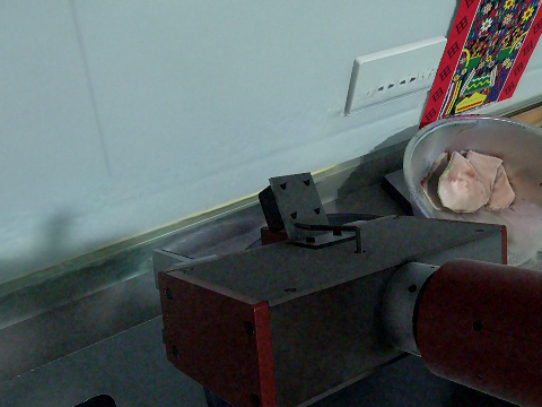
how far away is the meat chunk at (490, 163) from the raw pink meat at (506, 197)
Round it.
2 in
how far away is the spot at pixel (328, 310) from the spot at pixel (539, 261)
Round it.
26 in
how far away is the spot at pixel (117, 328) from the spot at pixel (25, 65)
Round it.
14 in
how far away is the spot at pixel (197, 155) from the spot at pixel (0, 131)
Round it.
9 in
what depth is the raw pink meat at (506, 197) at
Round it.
32 in
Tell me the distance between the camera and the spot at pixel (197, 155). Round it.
26 in
